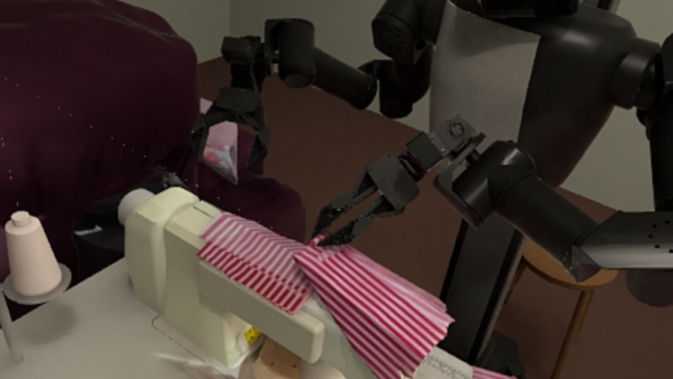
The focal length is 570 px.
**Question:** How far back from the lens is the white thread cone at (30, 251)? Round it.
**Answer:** about 3ft

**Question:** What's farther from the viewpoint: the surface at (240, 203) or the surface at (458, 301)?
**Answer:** the surface at (240, 203)

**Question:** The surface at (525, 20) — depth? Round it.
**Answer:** about 3ft

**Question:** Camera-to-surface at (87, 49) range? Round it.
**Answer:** about 5ft

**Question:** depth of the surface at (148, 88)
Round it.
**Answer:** about 5ft

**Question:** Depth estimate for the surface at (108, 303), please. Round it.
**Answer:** about 4ft

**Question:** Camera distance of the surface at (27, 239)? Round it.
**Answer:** about 3ft

